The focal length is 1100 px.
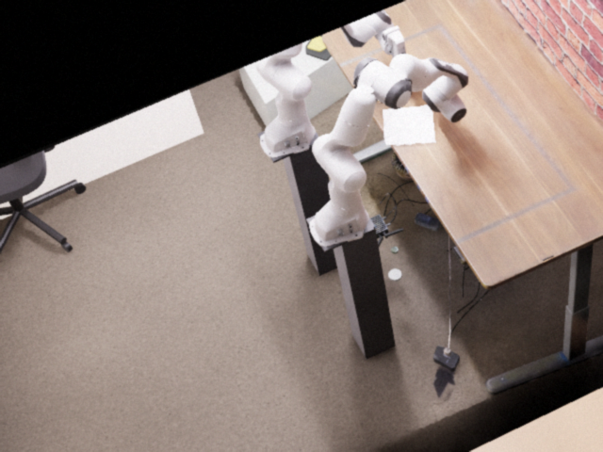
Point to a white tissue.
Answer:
(420,124)

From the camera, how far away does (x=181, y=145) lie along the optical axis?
566.1 centimetres

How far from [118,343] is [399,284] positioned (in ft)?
4.28

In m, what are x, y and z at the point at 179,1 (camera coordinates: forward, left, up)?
(2.543, 0.283, 0.521)

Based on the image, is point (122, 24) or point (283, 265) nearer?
point (122, 24)

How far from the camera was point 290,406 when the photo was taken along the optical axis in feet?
15.26

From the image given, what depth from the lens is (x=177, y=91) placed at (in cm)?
242.2

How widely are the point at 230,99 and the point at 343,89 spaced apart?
2.011ft

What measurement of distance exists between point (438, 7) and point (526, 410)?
174.2 centimetres

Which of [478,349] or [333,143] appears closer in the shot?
[333,143]

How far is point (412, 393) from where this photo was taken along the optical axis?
4.60 m

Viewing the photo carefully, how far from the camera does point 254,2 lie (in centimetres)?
250.0

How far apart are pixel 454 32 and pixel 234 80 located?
162.5cm

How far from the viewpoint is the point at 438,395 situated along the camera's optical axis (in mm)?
4574

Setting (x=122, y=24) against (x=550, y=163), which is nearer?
(x=122, y=24)

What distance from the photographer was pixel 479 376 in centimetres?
459.7

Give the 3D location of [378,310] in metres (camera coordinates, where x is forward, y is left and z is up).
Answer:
(4.485, -0.314, -0.345)

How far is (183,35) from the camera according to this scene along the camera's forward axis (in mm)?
2470
